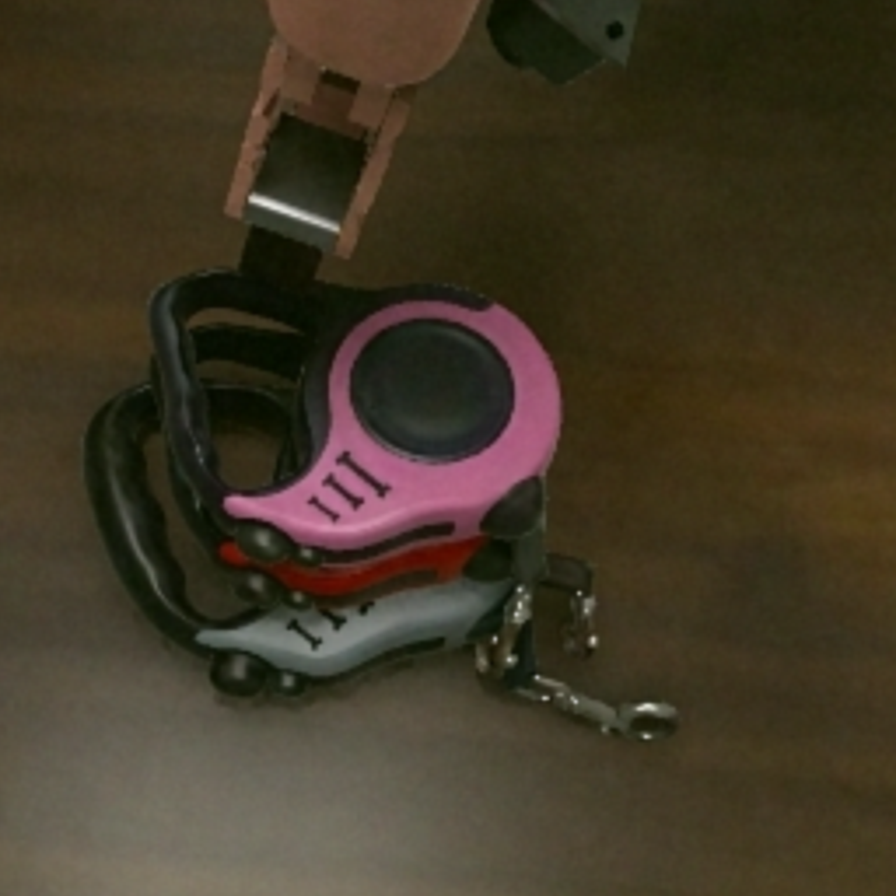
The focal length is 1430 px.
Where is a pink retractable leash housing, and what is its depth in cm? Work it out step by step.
Position in the image: (372, 407)
Endpoints: (175, 457), (545, 487)
Size in pixels = √((545 − 175)² + (487 − 457)²) = 371 px
Actual size ≈ 10.6 cm
Distance from the camera = focal length × actual size / size in pixels = 1430 × 10.6 / 371 = 40.9 cm
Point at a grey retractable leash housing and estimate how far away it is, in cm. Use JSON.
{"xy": [383, 631], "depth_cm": 44.1}
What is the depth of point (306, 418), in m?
0.409
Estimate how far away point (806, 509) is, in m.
0.503
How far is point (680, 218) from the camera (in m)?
0.562
